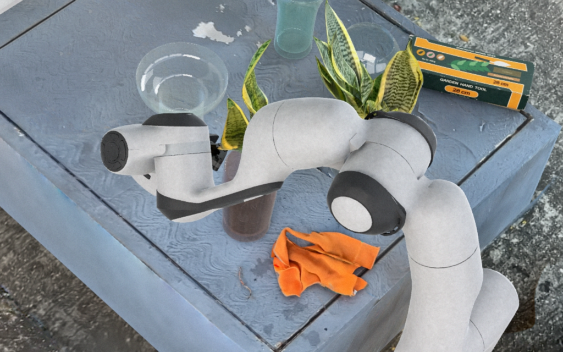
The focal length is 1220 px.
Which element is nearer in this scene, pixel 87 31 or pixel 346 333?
pixel 346 333

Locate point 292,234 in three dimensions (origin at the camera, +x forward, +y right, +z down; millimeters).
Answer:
(2447, 23, 116)

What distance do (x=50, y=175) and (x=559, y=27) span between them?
151.4cm

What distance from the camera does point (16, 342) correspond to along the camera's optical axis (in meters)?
2.639

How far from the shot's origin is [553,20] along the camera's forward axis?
3.328 m

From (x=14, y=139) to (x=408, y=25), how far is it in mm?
950

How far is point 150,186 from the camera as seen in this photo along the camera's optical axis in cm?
218.4

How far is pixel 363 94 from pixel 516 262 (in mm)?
663

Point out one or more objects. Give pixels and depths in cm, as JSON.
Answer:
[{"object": "orange cloth", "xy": [294, 266], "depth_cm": 241.8}, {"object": "empty glass vase", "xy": [176, 75], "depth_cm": 255.9}, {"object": "snake plant", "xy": [373, 93], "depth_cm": 251.7}]

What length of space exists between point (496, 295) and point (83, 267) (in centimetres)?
105.3

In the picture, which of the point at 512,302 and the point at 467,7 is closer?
the point at 512,302

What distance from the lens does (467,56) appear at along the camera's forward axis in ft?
9.000

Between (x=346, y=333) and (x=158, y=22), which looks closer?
(x=346, y=333)

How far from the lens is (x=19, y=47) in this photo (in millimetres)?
2730

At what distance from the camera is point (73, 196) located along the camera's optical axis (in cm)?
250.3

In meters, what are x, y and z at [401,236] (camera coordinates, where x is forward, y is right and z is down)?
(2.510, 0.246, 0.125)

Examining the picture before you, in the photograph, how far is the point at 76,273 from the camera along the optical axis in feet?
8.963

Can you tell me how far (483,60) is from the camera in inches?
107.77
